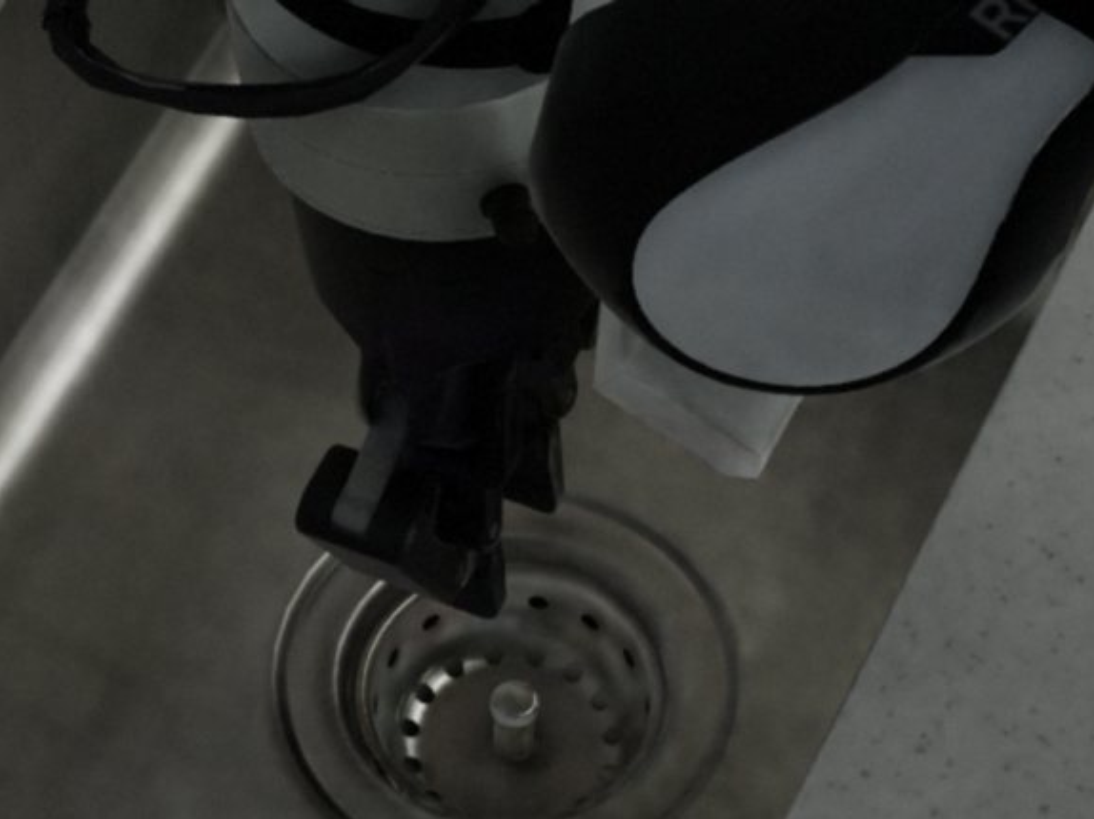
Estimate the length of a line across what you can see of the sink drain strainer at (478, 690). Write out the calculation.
Actual size: about 8.1 cm
Edges: (356, 690), (667, 690)
Apparent size = 667 - 356 = 311 px
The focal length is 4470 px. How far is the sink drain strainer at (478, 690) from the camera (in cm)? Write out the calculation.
Distance from the camera = focal length * actual size / apparent size = 4470 * 8.1 / 311 = 116.4 cm
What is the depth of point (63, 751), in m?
1.14
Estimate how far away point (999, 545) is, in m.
1.00
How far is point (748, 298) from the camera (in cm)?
82.0
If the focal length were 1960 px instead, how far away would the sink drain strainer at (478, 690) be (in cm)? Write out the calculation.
Distance from the camera = focal length * actual size / apparent size = 1960 * 8.1 / 311 = 51.0 cm
